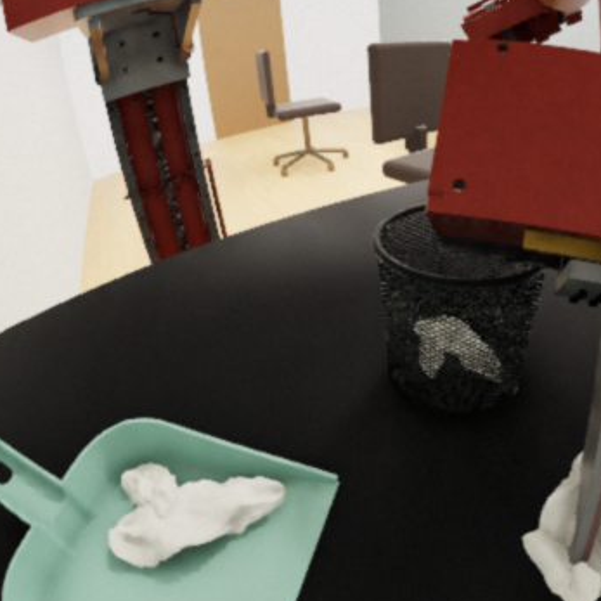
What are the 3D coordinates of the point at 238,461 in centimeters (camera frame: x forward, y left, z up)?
(22.0, 3.5, -8.2)

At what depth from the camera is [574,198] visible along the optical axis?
0.379ft

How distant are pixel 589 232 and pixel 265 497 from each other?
0.18m

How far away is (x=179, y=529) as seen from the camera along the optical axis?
18.3 cm

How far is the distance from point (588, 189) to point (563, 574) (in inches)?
5.02

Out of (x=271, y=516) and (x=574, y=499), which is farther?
(x=271, y=516)

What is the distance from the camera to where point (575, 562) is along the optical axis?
108mm

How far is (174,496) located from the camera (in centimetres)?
20.2

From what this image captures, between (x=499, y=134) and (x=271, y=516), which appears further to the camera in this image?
(x=271, y=516)

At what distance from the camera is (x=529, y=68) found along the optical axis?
126 millimetres

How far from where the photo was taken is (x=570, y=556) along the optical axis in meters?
0.11

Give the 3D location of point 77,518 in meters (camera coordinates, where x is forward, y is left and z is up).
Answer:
(0.202, 0.128, -0.112)

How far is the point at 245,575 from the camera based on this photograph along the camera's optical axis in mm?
171

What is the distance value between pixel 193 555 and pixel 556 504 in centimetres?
16.3

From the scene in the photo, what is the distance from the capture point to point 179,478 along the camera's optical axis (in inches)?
8.79

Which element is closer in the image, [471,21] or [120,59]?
[471,21]
